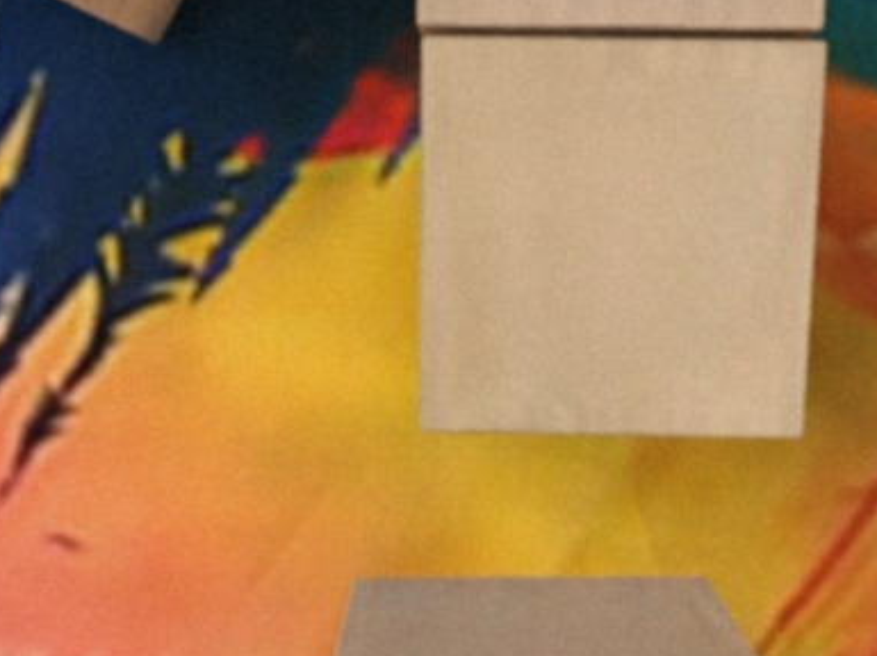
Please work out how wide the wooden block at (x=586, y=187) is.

2.3 inches, roughly.

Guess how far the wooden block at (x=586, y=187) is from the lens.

6.7 inches, roughly.

